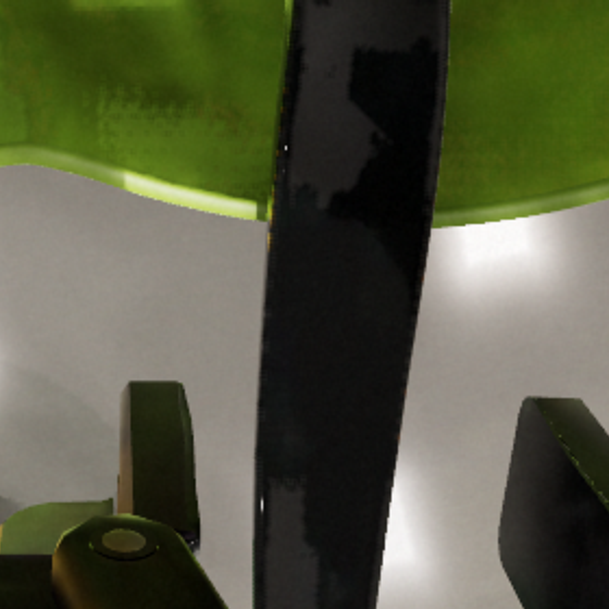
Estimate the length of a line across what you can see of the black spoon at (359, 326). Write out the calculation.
Physical span ≈ 1.9 cm
Edge pixels: (261, 318), (415, 332)
Span in pixels = √((415 - 261)² + (332 - 318)²) = 155 px
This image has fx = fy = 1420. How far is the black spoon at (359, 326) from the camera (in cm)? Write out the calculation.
Distance from the camera = focal length · physical span / span in pixels = 1420 · 1.9 / 155 = 17.4 cm
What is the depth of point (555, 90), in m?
0.194
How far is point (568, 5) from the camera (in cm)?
20.2
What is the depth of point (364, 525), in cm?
18.5
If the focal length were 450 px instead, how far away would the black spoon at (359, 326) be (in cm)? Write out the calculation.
Distance from the camera = focal length · physical span / span in pixels = 450 · 1.9 / 155 = 5.5 cm
